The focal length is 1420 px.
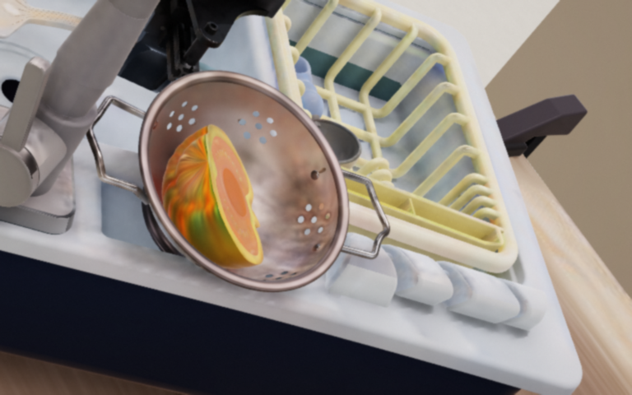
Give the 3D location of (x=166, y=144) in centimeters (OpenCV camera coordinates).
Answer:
(-6.3, -2.2, 59.8)

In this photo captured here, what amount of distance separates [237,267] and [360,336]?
0.078 m

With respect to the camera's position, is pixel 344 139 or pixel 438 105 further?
pixel 438 105

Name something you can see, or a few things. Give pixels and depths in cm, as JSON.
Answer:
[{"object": "metal colander", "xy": [272, 165], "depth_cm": 62.4}, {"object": "yellow dish drainer", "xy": [414, 211], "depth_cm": 68.8}]

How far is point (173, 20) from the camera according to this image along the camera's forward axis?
612 millimetres

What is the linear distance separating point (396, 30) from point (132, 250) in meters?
0.298

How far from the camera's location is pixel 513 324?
2.221 ft

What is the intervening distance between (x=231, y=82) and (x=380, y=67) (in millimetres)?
241

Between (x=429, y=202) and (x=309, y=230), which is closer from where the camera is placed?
(x=309, y=230)

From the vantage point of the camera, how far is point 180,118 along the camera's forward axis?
744mm

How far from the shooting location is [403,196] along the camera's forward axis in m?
0.693

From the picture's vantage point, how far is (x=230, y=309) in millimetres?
597

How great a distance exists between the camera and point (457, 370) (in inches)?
25.78

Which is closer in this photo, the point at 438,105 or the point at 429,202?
the point at 429,202

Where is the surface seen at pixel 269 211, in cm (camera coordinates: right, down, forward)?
(-2.0, 0.6, 61.9)

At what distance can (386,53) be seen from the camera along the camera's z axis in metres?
0.829

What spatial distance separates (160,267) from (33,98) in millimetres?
109

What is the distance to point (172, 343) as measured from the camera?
2.002 ft
